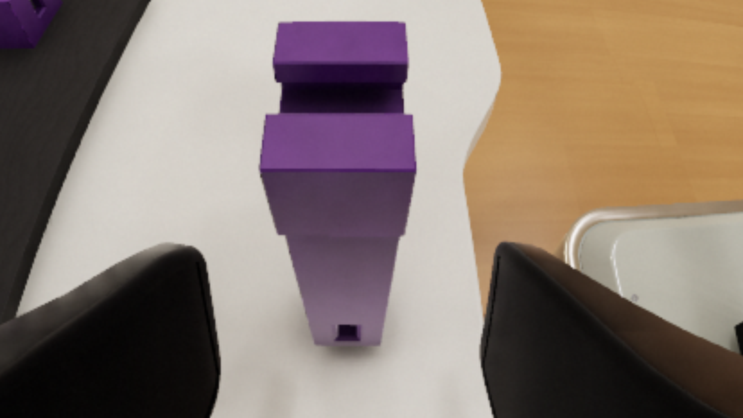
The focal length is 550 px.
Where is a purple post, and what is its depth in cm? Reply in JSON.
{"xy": [338, 95], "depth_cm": 8.7}
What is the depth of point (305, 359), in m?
0.160
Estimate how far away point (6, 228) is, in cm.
17.1
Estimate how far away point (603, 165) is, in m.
1.073
